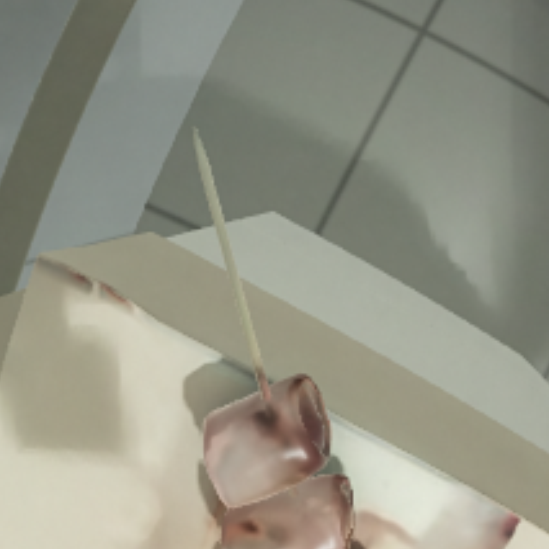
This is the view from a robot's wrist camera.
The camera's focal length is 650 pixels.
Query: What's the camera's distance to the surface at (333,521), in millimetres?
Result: 205mm
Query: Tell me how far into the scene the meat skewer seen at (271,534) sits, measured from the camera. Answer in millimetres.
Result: 206mm
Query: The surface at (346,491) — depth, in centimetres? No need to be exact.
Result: 23cm
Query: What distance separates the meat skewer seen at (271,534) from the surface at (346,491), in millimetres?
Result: 37mm
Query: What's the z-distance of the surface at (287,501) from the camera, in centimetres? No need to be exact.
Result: 21cm
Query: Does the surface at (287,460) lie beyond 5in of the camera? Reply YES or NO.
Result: YES
